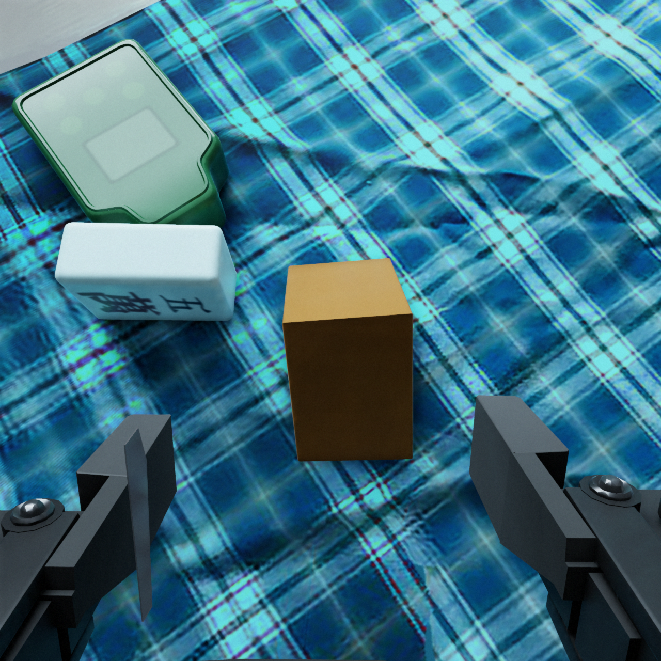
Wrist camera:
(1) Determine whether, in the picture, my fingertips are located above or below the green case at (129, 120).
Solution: below
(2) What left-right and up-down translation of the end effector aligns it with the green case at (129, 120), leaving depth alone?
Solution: 0.055 m to the left, then 0.058 m up
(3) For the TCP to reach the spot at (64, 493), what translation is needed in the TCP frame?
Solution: 0.063 m to the left, then 0.030 m down, then 0.034 m forward
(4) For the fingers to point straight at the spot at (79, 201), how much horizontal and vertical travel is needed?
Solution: 0.065 m to the left, then 0.037 m up
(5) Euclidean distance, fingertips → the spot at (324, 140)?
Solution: approximately 0.110 m
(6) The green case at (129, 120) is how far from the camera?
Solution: approximately 0.154 m
